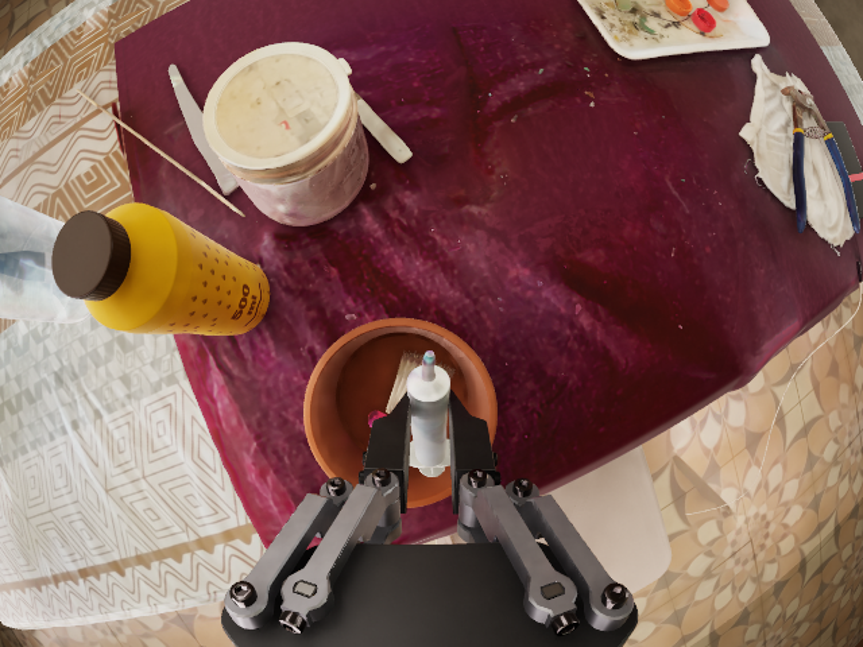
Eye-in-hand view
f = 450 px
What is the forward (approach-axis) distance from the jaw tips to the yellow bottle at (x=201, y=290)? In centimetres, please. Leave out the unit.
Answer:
4.7
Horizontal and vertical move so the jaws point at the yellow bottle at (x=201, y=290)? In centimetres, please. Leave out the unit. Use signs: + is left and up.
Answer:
(12.4, 3.1)
